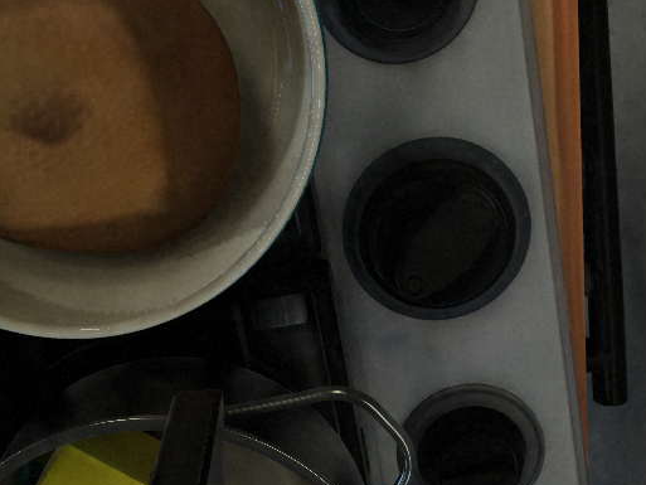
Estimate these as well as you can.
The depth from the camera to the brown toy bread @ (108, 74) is 245 millimetres.
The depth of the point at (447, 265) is 316 millimetres.
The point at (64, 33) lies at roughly 243 millimetres from the camera.
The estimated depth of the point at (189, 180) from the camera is 260 millimetres.
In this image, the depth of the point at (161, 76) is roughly 248 millimetres.
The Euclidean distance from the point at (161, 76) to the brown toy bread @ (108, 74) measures 12 millimetres.
